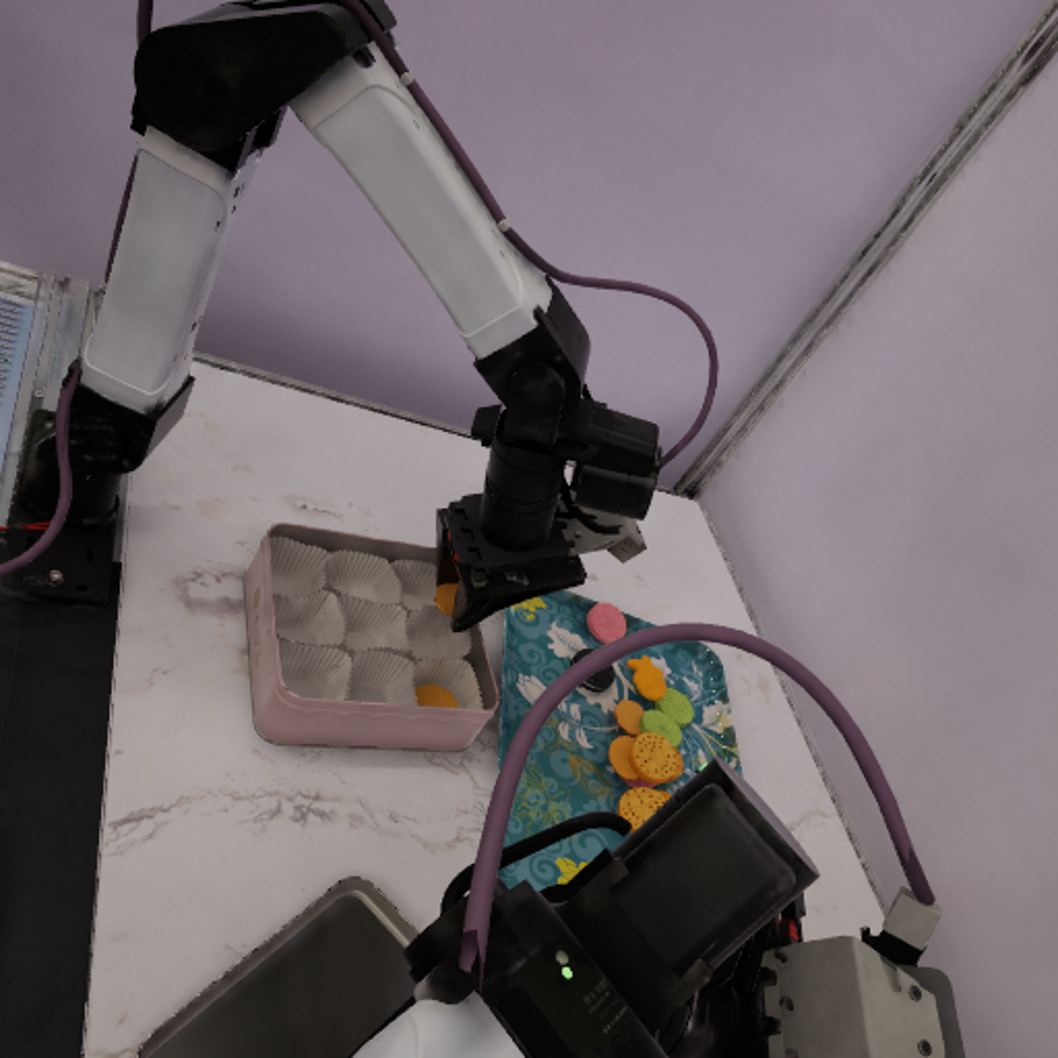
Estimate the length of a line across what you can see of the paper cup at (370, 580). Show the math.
Physical span ≈ 6.6 cm
Endpoints: (326, 568), (400, 589)
Span in pixels = √((400 − 326)² + (589 − 568)²) = 77 px
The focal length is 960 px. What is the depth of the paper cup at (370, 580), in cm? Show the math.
Depth = focal length × physical span ÷ span in pixels = 960 × 6.6 ÷ 77 = 82.3 cm
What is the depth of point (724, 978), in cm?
38.8
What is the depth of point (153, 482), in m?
0.829
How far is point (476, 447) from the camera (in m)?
1.128
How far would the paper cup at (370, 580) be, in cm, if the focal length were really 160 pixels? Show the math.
Depth = focal length × physical span ÷ span in pixels = 160 × 6.6 ÷ 77 = 13.7 cm
